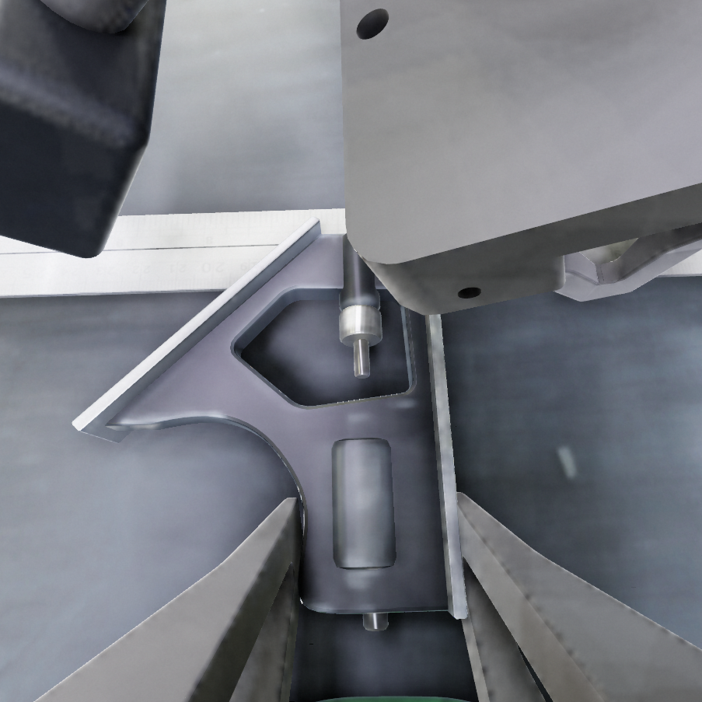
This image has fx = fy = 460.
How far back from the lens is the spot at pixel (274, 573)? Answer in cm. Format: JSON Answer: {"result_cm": 7.9}
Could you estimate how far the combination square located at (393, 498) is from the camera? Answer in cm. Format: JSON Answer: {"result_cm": 10.3}
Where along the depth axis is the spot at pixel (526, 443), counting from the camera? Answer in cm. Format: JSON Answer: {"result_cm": 13.0}
